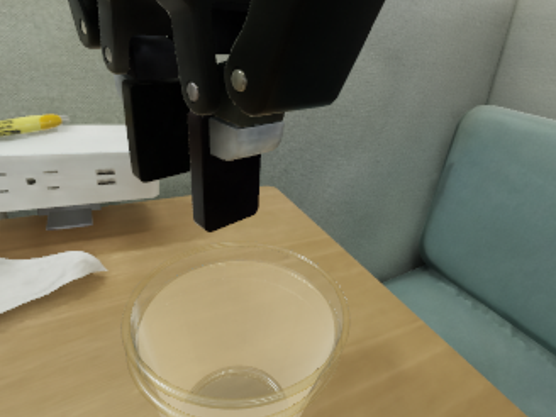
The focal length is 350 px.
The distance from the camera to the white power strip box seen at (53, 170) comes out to 27.4 cm.
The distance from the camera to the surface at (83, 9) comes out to 12.2 cm.
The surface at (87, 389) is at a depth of 20.9 cm.
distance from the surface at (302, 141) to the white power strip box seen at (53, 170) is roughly 36.0 cm
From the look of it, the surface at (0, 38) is 35.1 cm from the camera.
